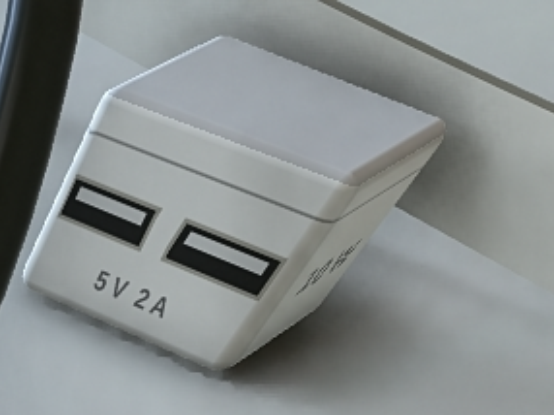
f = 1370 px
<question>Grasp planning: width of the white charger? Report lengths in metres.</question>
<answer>0.035 metres</answer>
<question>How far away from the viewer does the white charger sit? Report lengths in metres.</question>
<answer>0.157 metres</answer>
